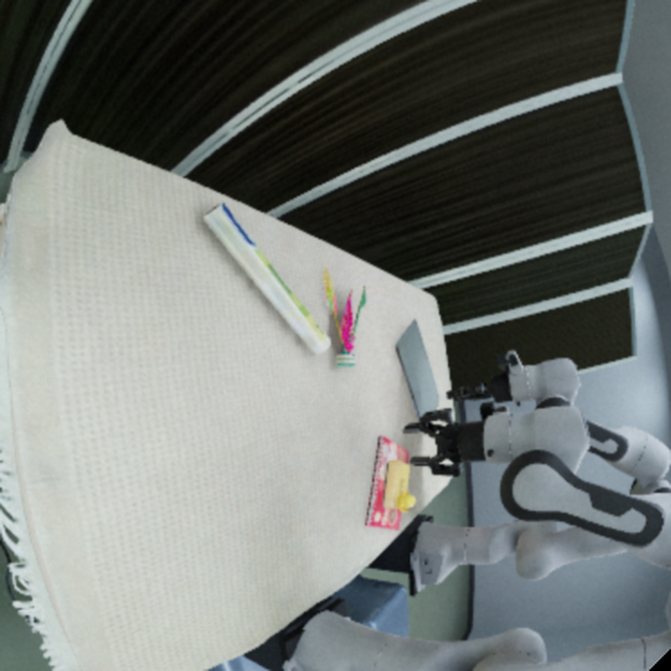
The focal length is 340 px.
### does the grey laptop seen at x=425, y=398 sit closer to the lens than the colourful feather shuttlecock seen at x=346, y=348 does
(Y/N)
N

### depth from camera for the red calendar seen at x=394, y=515
74.0 centimeters

### Compute the depth of pixel x=436, y=141 in camera coordinates.
105.4 centimeters

### Need depth of the yellow sponge seen at x=393, y=484 from the camera.
71.3 centimeters

